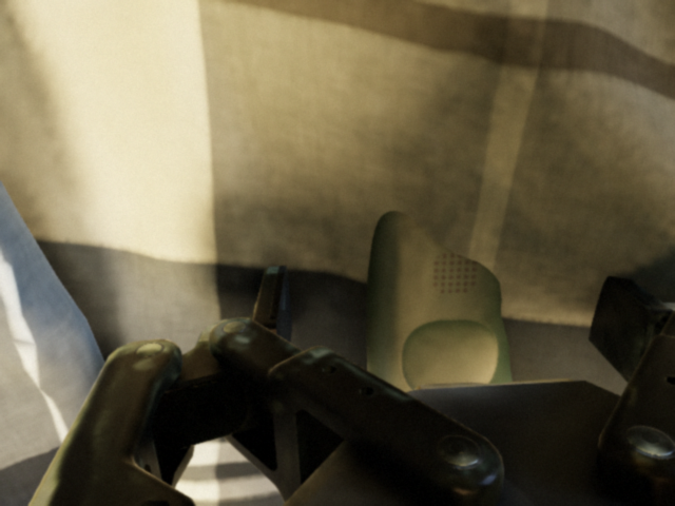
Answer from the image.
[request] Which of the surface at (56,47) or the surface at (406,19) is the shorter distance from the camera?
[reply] the surface at (406,19)
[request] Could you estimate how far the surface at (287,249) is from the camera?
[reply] 154 millimetres
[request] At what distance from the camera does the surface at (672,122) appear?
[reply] 126 millimetres
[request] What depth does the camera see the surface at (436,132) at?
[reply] 125 millimetres
